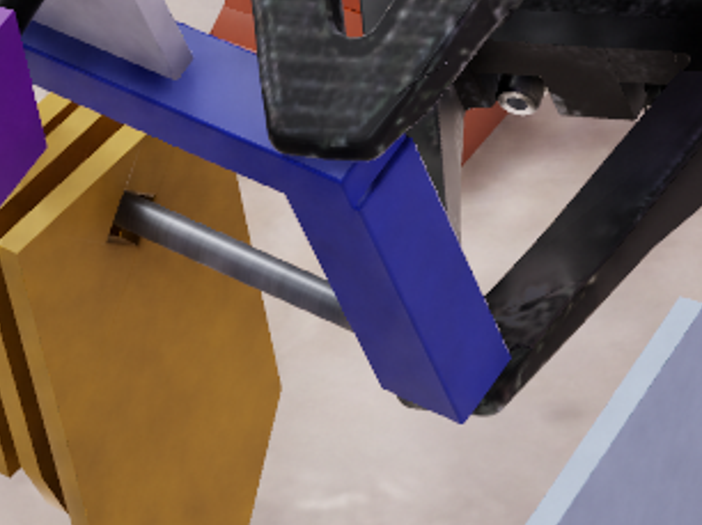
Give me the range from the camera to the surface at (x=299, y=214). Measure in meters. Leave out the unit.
0.503
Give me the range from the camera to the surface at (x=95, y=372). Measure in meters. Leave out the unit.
0.564
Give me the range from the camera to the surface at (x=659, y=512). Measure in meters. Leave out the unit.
0.420
